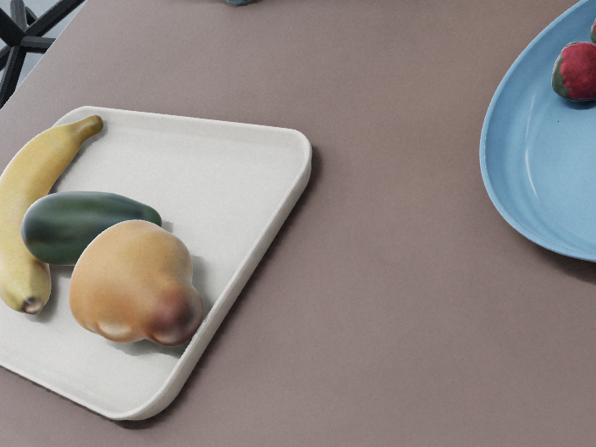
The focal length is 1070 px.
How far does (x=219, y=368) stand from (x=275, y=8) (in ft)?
1.08

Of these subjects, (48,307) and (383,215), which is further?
(48,307)

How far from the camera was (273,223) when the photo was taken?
659mm

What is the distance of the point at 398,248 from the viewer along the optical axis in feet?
2.01

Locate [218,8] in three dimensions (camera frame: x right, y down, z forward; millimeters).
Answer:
(-66, -177, 888)

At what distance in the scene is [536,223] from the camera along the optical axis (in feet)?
1.79

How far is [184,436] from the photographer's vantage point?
0.61m

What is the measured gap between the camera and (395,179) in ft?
2.12

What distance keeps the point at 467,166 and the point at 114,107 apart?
0.37m

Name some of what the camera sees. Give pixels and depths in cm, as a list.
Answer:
- orange pear [150, 284]: 62.8 cm
- yellow banana [23, 189]: 81.3 cm

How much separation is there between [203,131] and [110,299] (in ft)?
0.60

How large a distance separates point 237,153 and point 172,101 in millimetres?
123

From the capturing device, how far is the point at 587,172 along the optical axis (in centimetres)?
56.0

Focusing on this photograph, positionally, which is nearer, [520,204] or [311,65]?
[520,204]

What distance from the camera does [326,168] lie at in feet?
2.26

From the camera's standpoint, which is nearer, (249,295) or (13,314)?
(249,295)

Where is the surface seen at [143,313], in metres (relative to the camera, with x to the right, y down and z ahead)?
(-0.090, 0.053, 0.622)

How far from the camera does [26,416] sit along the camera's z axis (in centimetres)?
70.7
